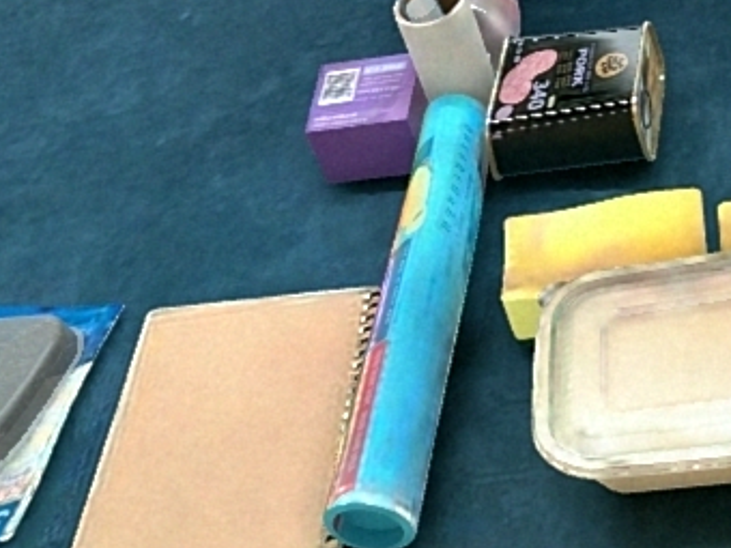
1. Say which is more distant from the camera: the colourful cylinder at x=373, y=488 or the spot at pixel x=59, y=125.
The spot at pixel x=59, y=125.
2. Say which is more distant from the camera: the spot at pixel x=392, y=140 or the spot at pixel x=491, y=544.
The spot at pixel x=392, y=140.
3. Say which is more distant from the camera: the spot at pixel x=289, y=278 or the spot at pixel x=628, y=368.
The spot at pixel x=289, y=278.
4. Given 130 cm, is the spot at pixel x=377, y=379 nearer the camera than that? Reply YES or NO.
YES.
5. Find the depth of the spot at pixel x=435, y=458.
73.7 cm.
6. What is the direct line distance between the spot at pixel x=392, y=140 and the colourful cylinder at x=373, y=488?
27.0 cm.
